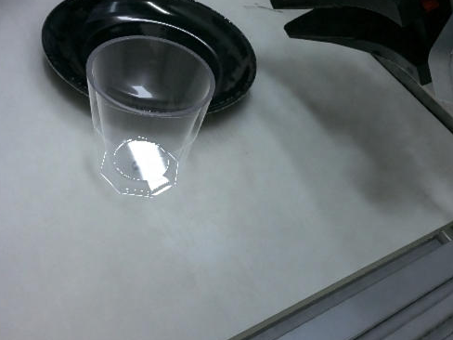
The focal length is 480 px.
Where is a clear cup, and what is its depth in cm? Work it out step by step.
Position in the image: (134, 92)
Endpoints: (145, 36), (164, 190)
Apparent size = √((164 − 145)² + (190 − 36)²) = 155 px
True size ≈ 8.8 cm
Distance = focal length × true size ÷ apparent size = 480 × 8.8 ÷ 155 = 27.3 cm
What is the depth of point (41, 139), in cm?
29.4
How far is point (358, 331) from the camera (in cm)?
28.2
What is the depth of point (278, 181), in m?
0.326
